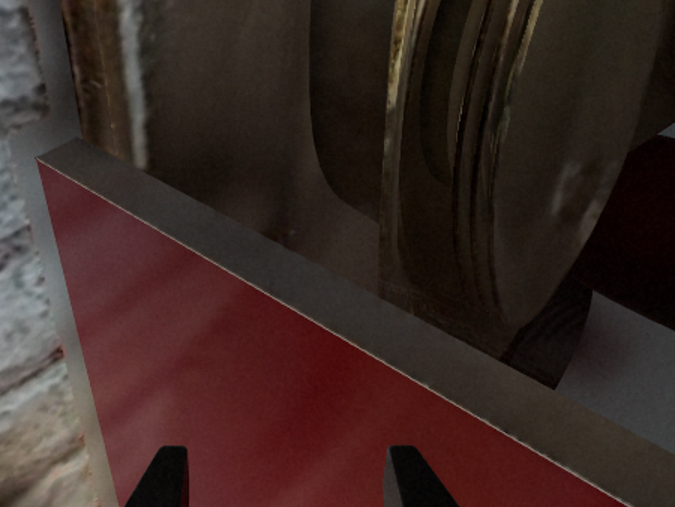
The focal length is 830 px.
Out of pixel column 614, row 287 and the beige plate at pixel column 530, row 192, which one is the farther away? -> Pixel column 614, row 287.
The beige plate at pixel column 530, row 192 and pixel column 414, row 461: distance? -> Around 27.3 cm.
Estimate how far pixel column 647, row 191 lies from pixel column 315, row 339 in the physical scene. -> Around 30.1 cm.
